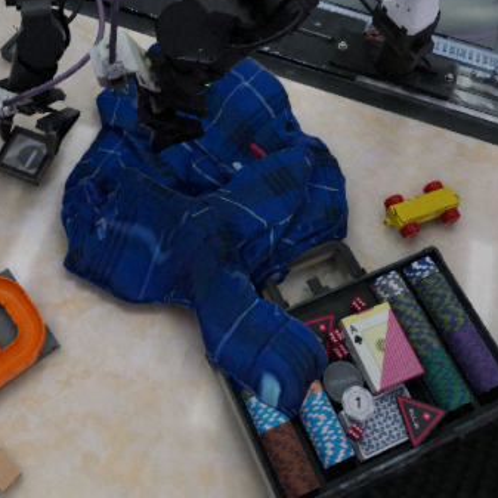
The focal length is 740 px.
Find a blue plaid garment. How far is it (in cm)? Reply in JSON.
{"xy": [271, 191], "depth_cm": 97.6}
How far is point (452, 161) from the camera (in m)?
1.11
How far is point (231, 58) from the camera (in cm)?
80.3
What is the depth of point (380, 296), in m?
0.95
